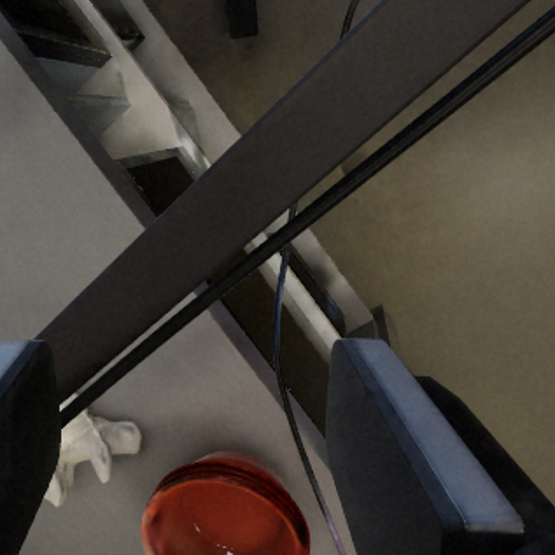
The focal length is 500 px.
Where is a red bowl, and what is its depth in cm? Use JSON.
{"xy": [251, 547], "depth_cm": 51.2}
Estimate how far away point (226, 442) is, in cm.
51.1
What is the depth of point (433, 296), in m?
1.332
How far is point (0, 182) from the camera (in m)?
0.489
